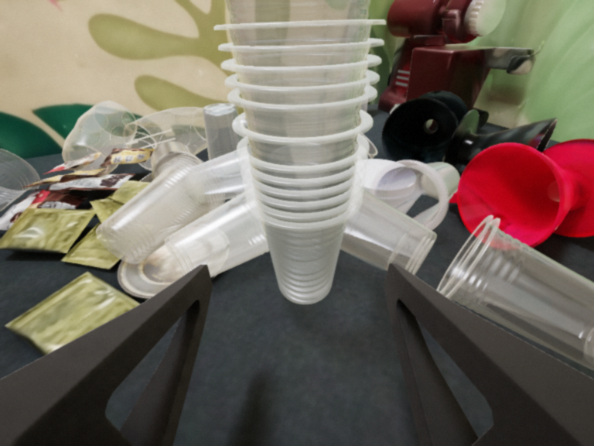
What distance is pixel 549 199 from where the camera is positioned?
231mm

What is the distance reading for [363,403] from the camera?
137mm

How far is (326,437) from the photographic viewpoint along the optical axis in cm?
12.6

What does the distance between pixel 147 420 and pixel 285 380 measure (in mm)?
80

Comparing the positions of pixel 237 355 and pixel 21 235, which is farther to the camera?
pixel 21 235

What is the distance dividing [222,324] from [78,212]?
19.9 centimetres

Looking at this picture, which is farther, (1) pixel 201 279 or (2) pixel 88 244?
(2) pixel 88 244

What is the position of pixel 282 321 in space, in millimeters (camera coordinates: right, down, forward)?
(-10, 67, 176)

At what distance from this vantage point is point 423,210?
276mm

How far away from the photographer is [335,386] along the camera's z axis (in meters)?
0.14

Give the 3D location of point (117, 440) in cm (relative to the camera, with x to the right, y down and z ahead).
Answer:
(-4.2, 5.1, 6.1)

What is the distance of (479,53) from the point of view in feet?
1.35

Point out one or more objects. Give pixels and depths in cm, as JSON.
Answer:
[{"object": "clear cup", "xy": [513, 276], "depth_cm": 14.4}]

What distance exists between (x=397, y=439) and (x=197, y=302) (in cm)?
11.6

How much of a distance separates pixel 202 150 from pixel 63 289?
29.3 cm

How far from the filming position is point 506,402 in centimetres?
5.0

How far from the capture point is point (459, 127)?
0.27 m

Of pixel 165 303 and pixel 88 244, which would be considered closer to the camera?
pixel 165 303
